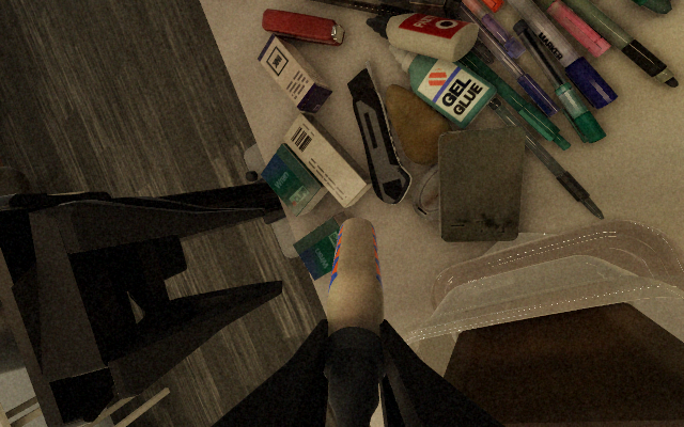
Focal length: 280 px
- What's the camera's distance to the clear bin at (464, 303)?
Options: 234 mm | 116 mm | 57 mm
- 234 mm
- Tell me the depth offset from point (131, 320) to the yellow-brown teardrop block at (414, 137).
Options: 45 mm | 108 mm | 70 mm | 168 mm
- 108 mm
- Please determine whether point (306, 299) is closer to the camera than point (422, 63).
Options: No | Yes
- No
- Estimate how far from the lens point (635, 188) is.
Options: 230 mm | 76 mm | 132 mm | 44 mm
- 230 mm
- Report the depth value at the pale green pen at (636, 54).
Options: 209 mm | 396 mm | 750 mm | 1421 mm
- 209 mm
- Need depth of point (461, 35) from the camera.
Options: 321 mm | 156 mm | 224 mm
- 224 mm
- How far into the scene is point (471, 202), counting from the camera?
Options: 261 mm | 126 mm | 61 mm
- 261 mm
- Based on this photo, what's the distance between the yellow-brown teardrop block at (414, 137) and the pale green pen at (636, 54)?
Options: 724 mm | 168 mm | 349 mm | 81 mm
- 168 mm
